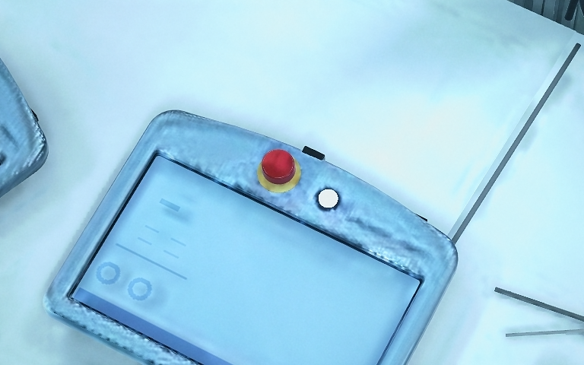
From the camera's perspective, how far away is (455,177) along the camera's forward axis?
68.34 inches

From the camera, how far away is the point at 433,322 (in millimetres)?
1678

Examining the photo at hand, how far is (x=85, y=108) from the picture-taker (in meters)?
1.782

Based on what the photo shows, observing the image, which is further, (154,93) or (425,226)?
(154,93)

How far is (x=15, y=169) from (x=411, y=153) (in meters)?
0.358

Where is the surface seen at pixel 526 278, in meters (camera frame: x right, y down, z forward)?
(0.207, 0.085, 1.691)

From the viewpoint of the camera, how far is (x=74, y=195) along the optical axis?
1.745m

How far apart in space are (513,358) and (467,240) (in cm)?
11.7

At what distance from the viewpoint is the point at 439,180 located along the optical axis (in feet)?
5.693

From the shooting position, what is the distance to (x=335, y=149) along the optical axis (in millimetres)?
1753

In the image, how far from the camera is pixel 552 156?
5.711ft

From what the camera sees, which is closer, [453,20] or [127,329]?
[127,329]

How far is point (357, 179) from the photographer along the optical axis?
169.4 centimetres

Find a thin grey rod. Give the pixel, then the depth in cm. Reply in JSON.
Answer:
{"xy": [508, 334], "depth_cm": 166.6}

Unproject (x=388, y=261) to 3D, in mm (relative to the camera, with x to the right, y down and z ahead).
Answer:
(84, 68, 1664)

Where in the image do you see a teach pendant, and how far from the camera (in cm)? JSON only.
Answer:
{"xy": [211, 246], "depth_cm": 167.9}

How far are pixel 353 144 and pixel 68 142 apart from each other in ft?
0.863

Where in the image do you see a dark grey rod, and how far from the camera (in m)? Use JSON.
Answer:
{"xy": [529, 299], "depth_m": 1.678}

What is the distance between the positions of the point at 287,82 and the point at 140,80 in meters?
0.138

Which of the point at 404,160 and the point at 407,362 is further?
the point at 404,160
